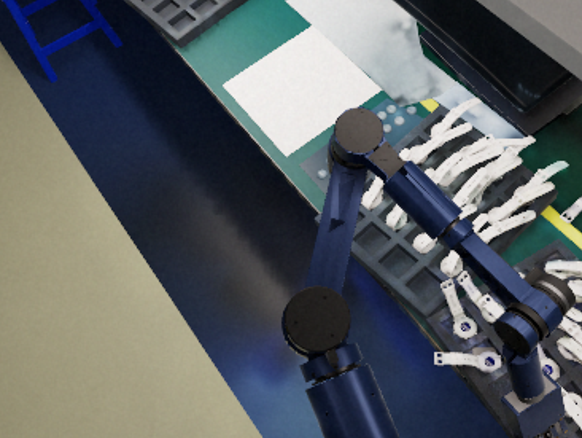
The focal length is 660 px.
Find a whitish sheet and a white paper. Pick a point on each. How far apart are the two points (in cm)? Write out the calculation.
Whitish sheet: at (369, 40), depth ≈ 171.5 cm
White paper: at (280, 94), depth ≈ 168.5 cm
Offset in the image plane ≈ 27.3 cm
Depth offset = 171.5 − 168.5 = 3.0 cm
Straight-line distance = √(offset in the image plane² + depth offset²) = √(27.3² + 3.0²) = 27.5 cm
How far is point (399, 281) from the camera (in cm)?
137.3
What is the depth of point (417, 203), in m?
0.92
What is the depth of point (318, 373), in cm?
85.7
